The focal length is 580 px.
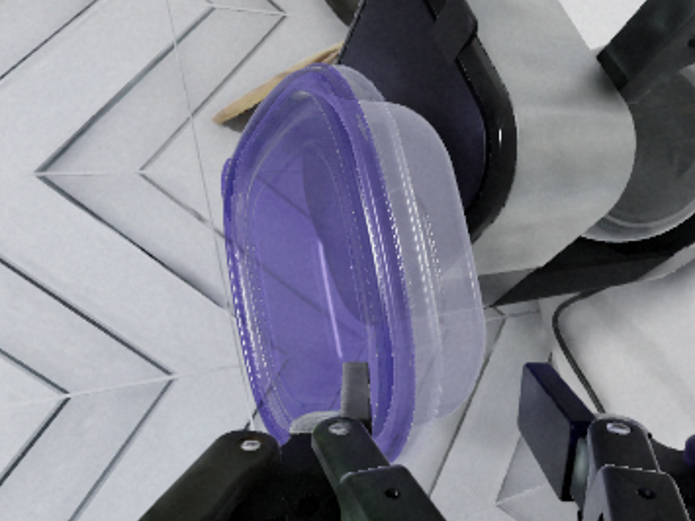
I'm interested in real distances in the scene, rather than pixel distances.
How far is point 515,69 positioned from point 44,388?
316mm

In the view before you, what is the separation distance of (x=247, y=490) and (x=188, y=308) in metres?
0.312

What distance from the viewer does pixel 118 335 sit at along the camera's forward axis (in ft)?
1.237

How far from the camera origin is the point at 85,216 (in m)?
0.395

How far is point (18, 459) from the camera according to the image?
331 millimetres

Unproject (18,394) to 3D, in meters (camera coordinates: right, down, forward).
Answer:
(-0.197, 0.082, 0.342)

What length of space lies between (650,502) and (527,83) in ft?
0.608

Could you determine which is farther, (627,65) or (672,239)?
(672,239)

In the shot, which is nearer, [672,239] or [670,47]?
[670,47]

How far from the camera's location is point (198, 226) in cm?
42.8

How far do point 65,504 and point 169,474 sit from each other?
6.0 centimetres

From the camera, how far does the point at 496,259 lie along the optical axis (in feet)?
0.914

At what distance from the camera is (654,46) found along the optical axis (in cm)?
28.3

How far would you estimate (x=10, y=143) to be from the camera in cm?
39.0

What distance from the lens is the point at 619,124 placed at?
25.5 centimetres

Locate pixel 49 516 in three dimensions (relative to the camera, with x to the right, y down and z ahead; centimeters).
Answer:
(-17.4, 15.1, 32.8)

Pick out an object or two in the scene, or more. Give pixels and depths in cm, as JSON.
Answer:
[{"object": "purple lid", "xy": [286, 210], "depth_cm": 27.5}, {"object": "lunch box", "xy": [453, 371], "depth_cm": 21.5}]
